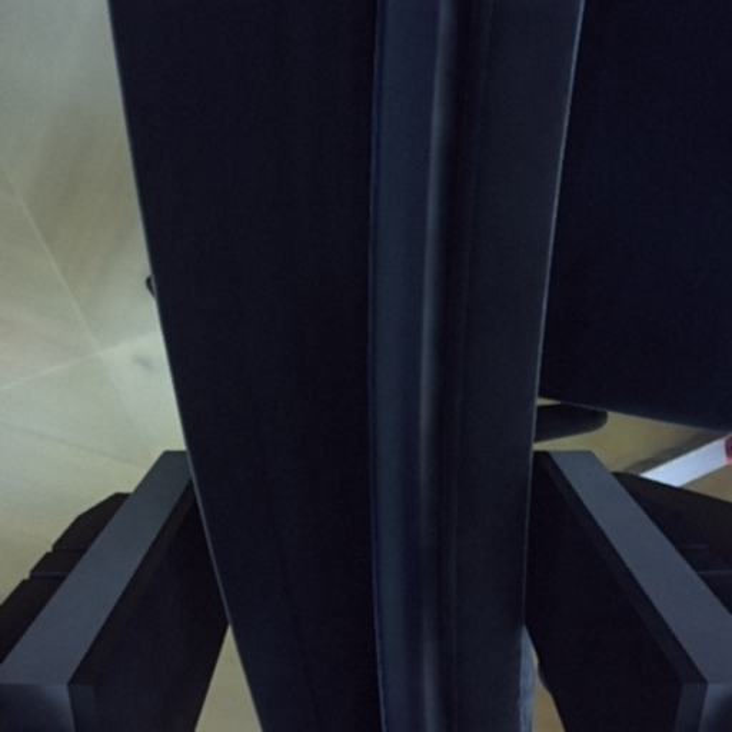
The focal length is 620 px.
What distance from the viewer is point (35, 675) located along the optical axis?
39 mm

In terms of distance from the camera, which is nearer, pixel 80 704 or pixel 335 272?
pixel 80 704

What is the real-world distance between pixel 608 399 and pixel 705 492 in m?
0.852

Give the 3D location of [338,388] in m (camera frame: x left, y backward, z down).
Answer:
(0.003, -0.064, 0.002)

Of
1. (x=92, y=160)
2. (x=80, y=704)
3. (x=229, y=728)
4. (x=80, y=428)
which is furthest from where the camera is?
(x=229, y=728)

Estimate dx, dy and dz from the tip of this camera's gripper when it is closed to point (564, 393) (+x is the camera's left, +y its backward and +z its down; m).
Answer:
(-0.148, -0.395, 0.000)

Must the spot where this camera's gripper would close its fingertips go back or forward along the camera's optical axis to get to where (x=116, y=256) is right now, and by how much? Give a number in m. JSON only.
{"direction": "forward", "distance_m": 0.726}

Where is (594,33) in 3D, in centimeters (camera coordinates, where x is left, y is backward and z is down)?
(-14.1, -38.1, -20.6)

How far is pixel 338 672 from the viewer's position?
0.064m

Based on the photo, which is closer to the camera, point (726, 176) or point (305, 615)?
point (305, 615)

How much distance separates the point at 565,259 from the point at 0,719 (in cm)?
43.2

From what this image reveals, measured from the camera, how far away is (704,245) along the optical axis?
450mm

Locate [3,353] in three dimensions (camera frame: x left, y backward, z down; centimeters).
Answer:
(46.9, -79.7, -1.6)

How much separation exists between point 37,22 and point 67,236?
9.51 inches

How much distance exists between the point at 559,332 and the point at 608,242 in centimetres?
7.0

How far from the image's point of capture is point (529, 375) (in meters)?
0.063

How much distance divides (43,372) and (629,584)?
2.916 ft

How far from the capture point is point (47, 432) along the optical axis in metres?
0.839

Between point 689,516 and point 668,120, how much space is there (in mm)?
363

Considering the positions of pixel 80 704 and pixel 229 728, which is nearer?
pixel 80 704

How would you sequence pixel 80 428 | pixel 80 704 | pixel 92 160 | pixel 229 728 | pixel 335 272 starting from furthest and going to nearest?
pixel 229 728
pixel 80 428
pixel 92 160
pixel 335 272
pixel 80 704

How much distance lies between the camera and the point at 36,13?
27.71 inches

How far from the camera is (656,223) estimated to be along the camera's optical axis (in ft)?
1.422

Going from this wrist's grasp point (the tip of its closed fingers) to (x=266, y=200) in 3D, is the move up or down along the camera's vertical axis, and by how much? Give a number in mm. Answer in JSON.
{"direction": "up", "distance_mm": 35}

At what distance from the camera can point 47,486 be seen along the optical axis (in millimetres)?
860

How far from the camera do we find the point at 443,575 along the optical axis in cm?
7.0

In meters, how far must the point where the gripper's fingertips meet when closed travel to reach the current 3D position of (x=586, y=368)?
0.423
